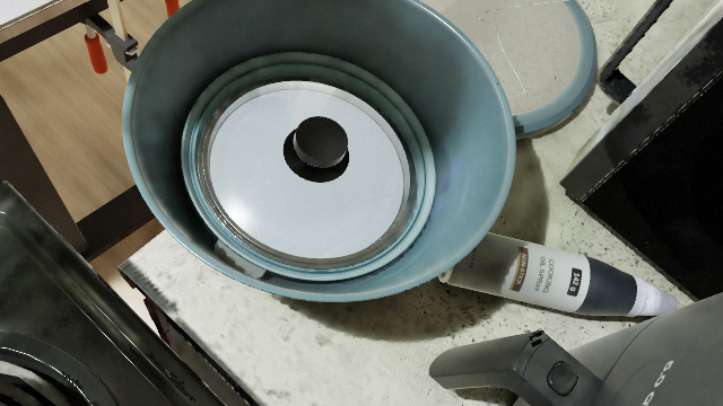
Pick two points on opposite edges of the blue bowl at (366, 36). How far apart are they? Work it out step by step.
Actual span ≈ 29.3 cm
Edge pixels: (125, 151), (516, 151)
Span in pixels = 516 − 125 = 391 px
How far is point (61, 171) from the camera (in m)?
1.46
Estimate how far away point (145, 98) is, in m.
0.47
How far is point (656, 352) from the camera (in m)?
0.35
